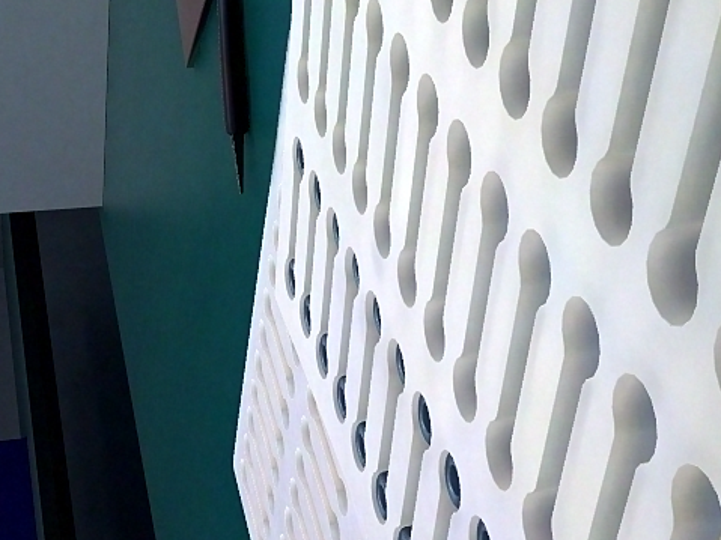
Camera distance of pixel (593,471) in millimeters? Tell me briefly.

172 millimeters, roughly.

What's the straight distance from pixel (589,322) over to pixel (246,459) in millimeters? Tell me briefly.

Looks like 342 millimeters.

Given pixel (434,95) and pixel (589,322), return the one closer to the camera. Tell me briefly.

That's pixel (589,322).

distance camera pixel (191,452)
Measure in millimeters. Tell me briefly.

The depth is 675 millimeters.

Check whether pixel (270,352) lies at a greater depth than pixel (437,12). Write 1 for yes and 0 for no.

1

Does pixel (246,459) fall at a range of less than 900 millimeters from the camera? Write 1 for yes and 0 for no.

1

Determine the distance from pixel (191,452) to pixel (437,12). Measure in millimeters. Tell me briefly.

494 millimeters

